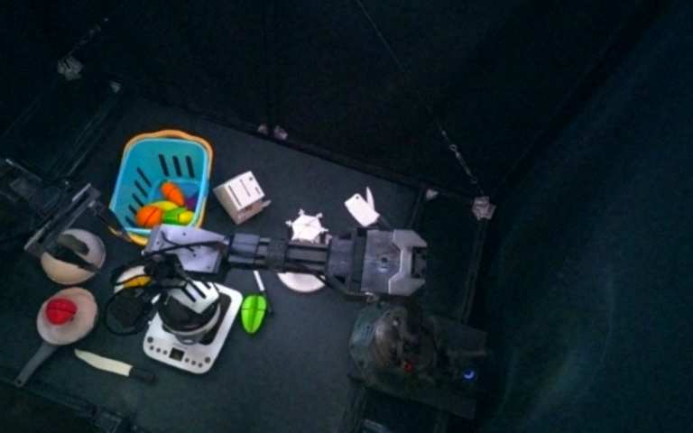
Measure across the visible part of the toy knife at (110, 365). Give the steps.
True span ≈ 17.4 cm
Edges: (75, 355), (155, 378)
Span in pixels = sqrt((155 - 75)^2 + (378 - 355)^2) = 83 px
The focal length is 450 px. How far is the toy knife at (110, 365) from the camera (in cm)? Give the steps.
Distance from the camera = focal length * true span / span in pixels = 450 * 17.4 / 83 = 94.3 cm
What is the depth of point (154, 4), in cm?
97.3
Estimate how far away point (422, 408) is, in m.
0.946
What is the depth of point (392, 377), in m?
0.928
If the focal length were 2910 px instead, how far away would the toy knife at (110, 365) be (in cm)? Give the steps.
Distance from the camera = focal length * true span / span in pixels = 2910 * 17.4 / 83 = 610.0 cm
